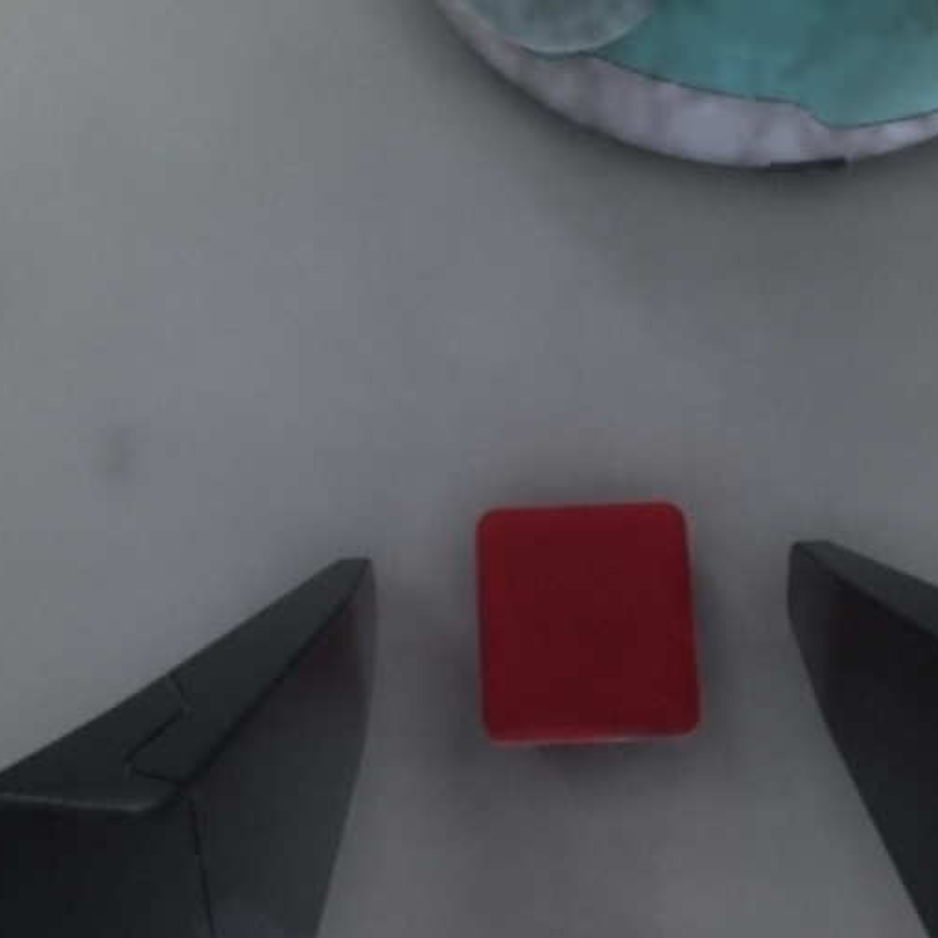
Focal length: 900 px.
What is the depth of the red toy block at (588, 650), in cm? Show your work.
Actual span ~ 2.6 cm
Endpoints: (582, 505), (592, 740)
Apparent span = sqrt((592 - 582)**2 + (740 - 505)**2) = 235 px
Distance = focal length * actual span / apparent span = 900 * 2.6 / 235 = 10.0 cm
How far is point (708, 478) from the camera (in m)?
0.130
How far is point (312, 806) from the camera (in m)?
0.082
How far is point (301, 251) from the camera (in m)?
0.138
